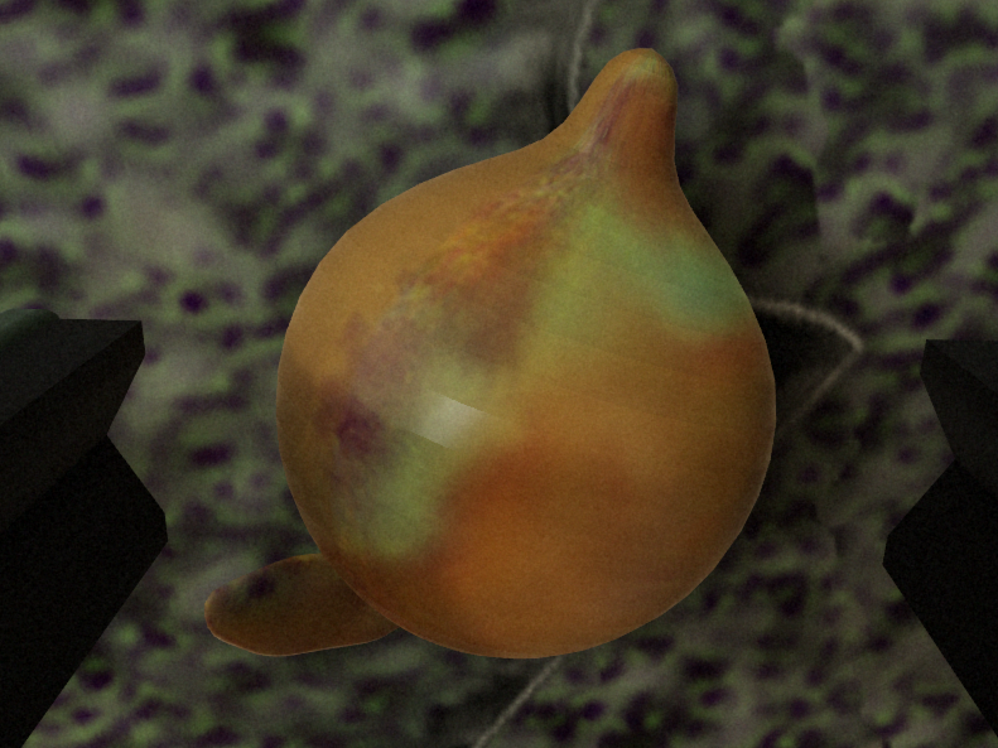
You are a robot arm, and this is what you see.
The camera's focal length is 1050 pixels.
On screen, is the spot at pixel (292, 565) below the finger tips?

Yes.

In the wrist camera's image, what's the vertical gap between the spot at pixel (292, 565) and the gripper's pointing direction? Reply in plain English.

You need 20 millimetres down.

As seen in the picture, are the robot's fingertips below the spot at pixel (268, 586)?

No.

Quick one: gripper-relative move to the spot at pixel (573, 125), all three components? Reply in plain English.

To get to the spot at pixel (573, 125): 4 millimetres to the right, 26 millimetres up and 6 millimetres forward.

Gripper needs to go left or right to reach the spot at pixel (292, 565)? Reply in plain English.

Left, no doubt.

